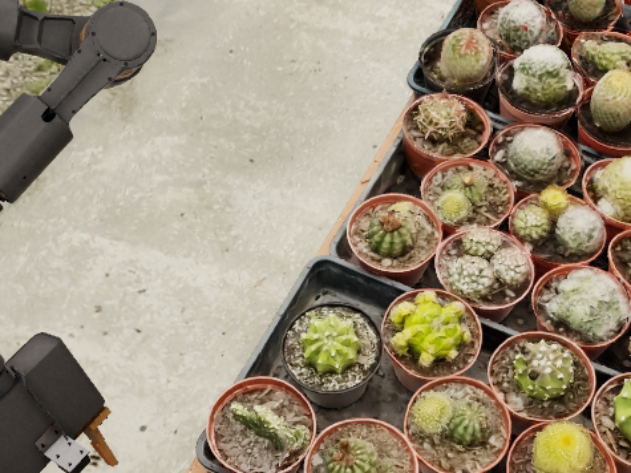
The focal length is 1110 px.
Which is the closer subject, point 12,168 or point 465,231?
point 12,168

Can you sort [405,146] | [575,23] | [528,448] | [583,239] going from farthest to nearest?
[575,23] > [405,146] > [583,239] > [528,448]

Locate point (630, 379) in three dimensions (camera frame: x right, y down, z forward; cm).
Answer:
(29.1, 13.2, 100.9)

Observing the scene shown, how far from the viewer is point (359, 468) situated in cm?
97.5

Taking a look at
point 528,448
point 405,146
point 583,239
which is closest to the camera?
point 528,448

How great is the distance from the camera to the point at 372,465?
98.3cm

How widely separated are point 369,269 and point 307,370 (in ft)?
0.47

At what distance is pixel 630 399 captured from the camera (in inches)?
38.94

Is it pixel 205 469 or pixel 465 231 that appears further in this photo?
pixel 465 231

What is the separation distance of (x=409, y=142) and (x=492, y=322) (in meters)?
0.24

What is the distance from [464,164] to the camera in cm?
122.2

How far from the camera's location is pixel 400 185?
127.6 centimetres

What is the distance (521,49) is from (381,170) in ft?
0.77

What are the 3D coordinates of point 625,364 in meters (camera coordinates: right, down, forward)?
(0.321, 0.133, 1.130)

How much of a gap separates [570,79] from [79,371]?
0.62 meters

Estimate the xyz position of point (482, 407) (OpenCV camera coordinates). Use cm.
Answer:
(15.5, 15.9, 102.0)

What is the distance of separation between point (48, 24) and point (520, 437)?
61.5cm

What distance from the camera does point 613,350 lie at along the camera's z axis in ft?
3.74

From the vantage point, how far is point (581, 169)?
1209mm

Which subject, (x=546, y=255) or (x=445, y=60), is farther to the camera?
(x=445, y=60)

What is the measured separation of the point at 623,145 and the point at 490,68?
0.627 feet

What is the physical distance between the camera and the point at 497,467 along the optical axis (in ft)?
3.49

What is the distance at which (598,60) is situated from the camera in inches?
50.63
